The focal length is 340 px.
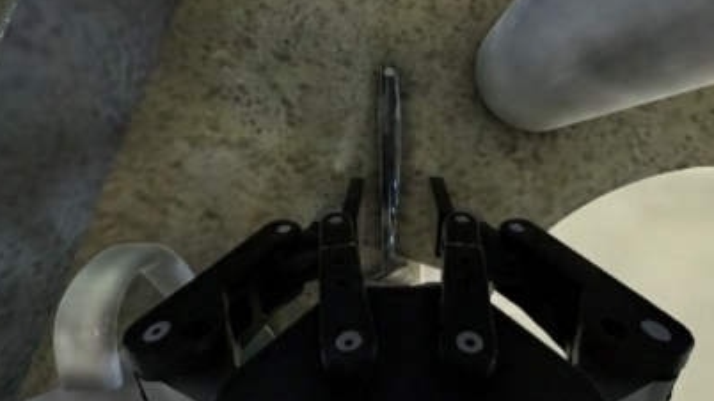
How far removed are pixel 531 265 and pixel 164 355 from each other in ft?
0.377

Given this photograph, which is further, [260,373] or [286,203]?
[286,203]

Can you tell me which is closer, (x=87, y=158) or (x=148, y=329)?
(x=148, y=329)

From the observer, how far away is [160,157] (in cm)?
20.8

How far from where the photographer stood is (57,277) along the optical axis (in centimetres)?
21.0

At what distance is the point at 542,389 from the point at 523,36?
12.0 centimetres

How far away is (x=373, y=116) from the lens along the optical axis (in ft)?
0.650

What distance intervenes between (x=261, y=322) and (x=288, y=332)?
3.5 cm

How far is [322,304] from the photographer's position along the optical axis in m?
0.088

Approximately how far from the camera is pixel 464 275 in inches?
3.67

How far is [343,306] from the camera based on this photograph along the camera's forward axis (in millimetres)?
87

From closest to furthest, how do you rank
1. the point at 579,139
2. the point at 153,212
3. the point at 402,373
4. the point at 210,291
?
the point at 402,373, the point at 210,291, the point at 579,139, the point at 153,212

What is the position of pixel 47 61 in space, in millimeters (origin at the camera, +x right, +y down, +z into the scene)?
(-128, -60, 150)

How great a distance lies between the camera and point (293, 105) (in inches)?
7.92

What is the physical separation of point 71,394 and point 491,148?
20.0 cm

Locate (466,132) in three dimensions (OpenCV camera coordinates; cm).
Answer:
(6.7, -4.2, 19.5)

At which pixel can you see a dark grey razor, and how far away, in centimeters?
(391, 270), 19.3 centimeters

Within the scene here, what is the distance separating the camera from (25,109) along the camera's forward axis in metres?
0.151
